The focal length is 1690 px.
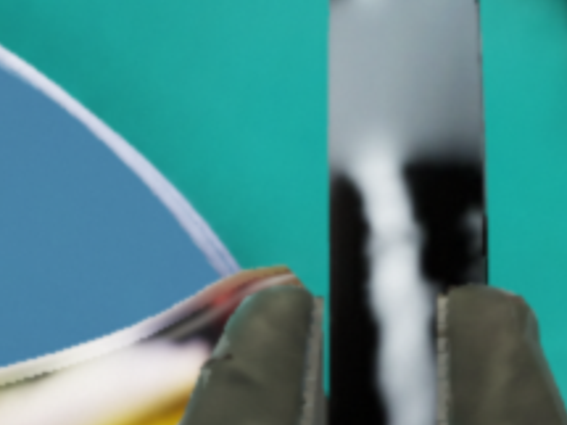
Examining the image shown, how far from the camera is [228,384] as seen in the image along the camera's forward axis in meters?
0.09

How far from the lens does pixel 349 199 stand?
10.4 cm

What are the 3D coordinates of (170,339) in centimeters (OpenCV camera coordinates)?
(-1.1, 1.3, 17.4)

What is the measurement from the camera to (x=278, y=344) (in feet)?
0.31

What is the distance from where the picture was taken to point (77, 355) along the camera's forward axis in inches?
6.88

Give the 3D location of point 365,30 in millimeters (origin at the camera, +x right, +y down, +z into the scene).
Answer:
(5, -11, 105)

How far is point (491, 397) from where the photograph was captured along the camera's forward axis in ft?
0.29

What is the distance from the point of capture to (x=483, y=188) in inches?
4.13

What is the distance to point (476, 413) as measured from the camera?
0.289 ft

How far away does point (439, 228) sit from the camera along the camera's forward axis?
0.10m

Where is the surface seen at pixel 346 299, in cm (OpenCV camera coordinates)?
(0.4, 0.5, 10.3)

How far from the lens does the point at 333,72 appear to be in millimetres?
105
